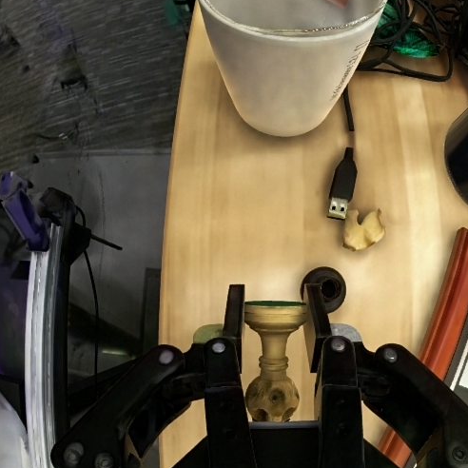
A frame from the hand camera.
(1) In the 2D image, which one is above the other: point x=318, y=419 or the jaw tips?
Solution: the jaw tips
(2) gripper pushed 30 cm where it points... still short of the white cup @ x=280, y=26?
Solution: no
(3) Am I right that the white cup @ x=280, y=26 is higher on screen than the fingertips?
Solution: yes
